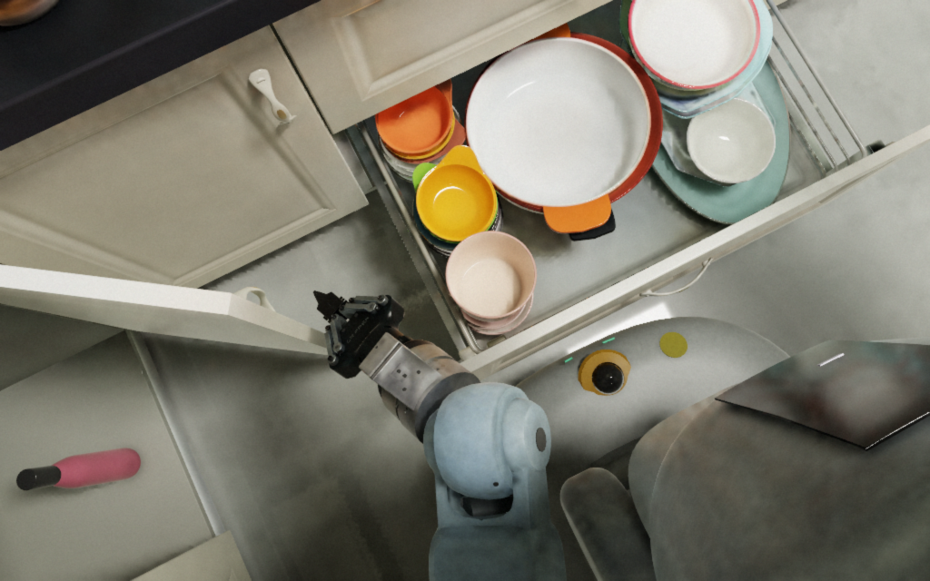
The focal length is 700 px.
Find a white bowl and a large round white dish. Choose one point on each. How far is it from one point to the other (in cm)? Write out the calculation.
White bowl: pixel (741, 131), depth ≈ 104.8 cm
Large round white dish: pixel (539, 113), depth ≈ 103.5 cm
Offset in the image plane ≈ 30.4 cm
Depth offset = 104.8 - 103.5 = 1.3 cm
Distance = √(offset in the image plane² + depth offset²) = √(30.4² + 1.3²) = 30.4 cm
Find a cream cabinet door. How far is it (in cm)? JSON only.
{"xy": [245, 329], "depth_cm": 72.4}
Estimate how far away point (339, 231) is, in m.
1.278
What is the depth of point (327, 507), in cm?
120.4
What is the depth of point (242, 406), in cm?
123.3
